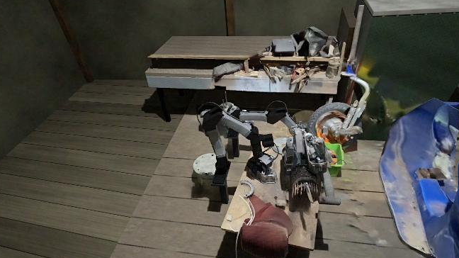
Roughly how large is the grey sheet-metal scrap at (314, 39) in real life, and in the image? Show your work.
Real size ≈ 22.6 cm
Opposite edges: (296, 46), (327, 35)
Size in the image = √((327 - 296)² + (46 - 35)²) = 33 px
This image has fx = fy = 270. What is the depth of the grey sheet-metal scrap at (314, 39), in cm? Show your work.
Depth = focal length × real size / size in the image = 270 × 22.6 / 33 = 184.9 cm
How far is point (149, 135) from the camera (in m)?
2.471
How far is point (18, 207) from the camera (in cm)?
200.2
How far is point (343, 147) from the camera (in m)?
2.014
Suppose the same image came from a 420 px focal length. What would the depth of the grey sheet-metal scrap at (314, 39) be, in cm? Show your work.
Depth = focal length × real size / size in the image = 420 × 22.6 / 33 = 287.6 cm
